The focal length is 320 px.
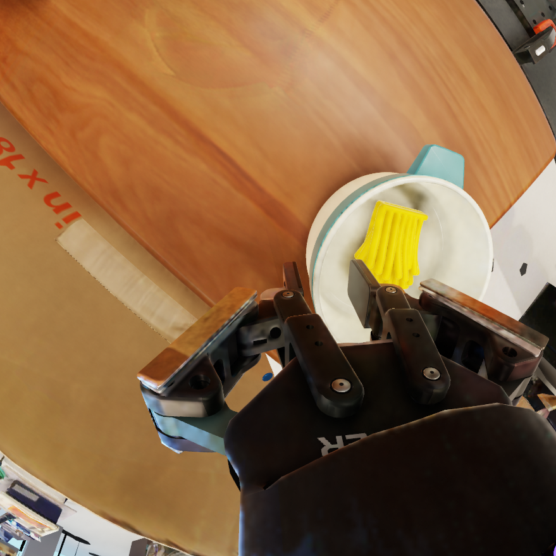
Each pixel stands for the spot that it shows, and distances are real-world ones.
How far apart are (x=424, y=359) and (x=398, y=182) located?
4.17 inches

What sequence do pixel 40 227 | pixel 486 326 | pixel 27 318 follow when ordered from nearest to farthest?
pixel 486 326 < pixel 27 318 < pixel 40 227

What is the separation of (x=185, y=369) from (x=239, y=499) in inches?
6.65

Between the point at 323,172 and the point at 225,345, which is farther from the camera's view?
the point at 323,172

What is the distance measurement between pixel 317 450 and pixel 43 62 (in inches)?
11.54

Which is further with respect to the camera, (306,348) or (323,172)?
(323,172)

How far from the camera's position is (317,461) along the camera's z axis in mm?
44

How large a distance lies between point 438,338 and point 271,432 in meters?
0.092

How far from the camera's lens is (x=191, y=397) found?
2.99 inches

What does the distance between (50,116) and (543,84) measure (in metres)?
0.476

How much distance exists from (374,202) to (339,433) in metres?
0.181

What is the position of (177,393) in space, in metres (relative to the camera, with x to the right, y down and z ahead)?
(-0.026, 0.031, 0.076)

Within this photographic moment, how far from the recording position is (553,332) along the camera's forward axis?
1016mm

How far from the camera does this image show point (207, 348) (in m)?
0.095

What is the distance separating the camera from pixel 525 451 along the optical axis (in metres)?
0.031

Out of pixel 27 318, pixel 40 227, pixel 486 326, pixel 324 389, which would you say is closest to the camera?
pixel 324 389

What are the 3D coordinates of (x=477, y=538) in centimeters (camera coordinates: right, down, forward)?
(2.3, 2.9, 2.2)

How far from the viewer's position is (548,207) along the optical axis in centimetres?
100.2

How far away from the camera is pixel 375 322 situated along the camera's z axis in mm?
133

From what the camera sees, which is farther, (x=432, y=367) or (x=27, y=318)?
(x=27, y=318)

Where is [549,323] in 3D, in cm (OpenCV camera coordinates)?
(123.7, 21.4, 105.0)

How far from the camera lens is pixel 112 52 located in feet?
0.527

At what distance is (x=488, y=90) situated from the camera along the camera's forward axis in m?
0.182
